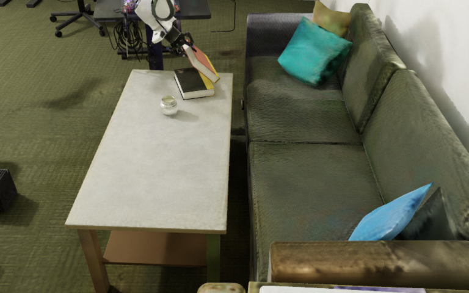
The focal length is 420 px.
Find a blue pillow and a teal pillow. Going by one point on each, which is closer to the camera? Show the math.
Blue pillow: pixel (400, 212), depth ≈ 122.8 cm
Teal pillow: pixel (312, 43), depth ≈ 220.7 cm
Depths: 122.8 < 220.7
Closer: blue pillow
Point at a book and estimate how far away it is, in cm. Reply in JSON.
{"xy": [189, 84], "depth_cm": 209.7}
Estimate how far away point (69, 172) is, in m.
2.280
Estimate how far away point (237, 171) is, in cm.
233.4
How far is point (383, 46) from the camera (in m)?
1.915
